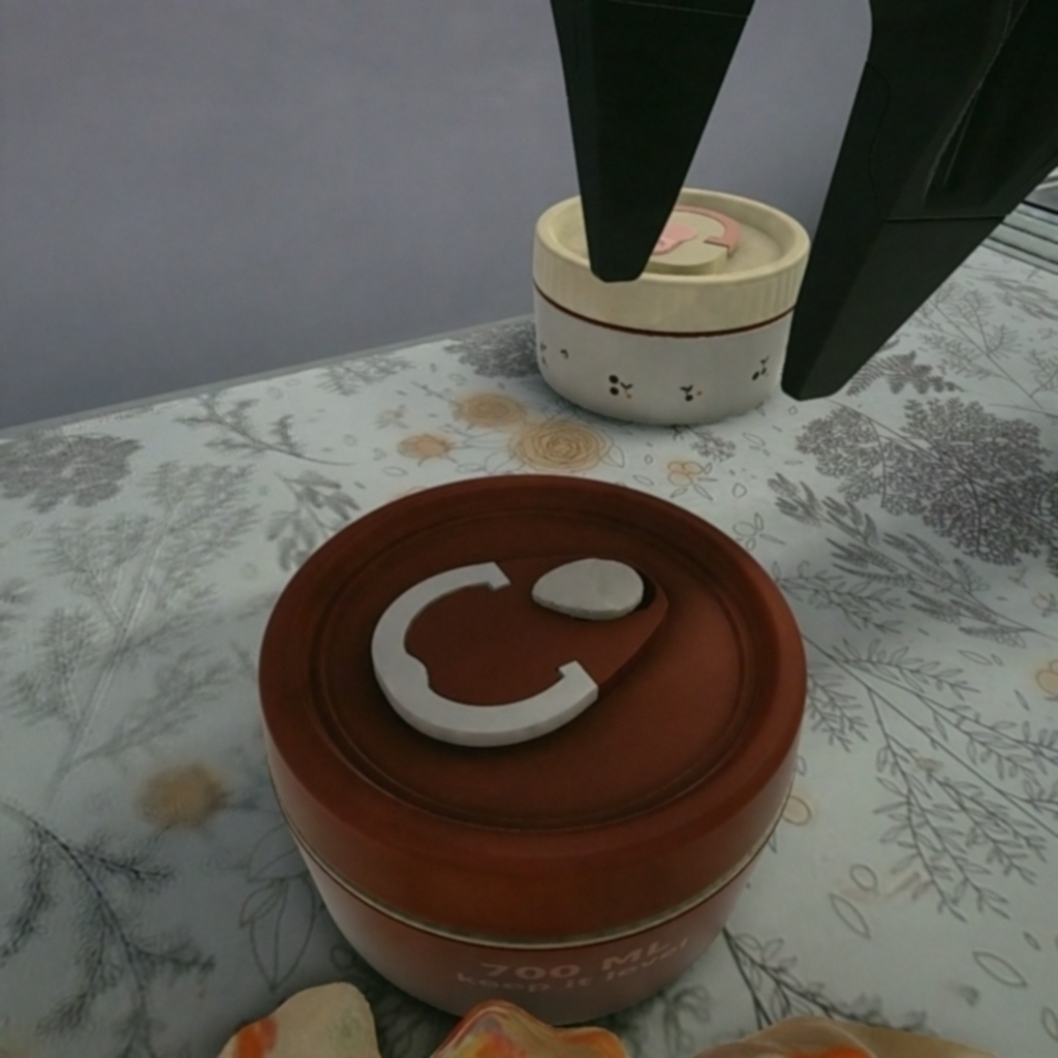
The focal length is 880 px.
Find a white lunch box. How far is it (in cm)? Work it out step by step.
Location: (655, 377)
Endpoints: (537, 344), (780, 370)
Apparent size = sqrt((780 - 537)^2 + (370 - 344)^2) = 244 px
Real size ≈ 10.6 cm
Distance from the camera = focal length * real size / apparent size = 880 * 10.6 / 244 = 38.2 cm
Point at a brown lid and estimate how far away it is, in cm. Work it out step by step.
Location: (469, 678)
Endpoints: (260, 705), (805, 705)
Apparent size = 805 - 260 = 545 px
Real size ≈ 10.5 cm
Distance from the camera = focal length * real size / apparent size = 880 * 10.5 / 545 = 17.0 cm
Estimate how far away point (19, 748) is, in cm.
23.9
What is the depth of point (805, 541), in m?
0.312
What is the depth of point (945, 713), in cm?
25.1
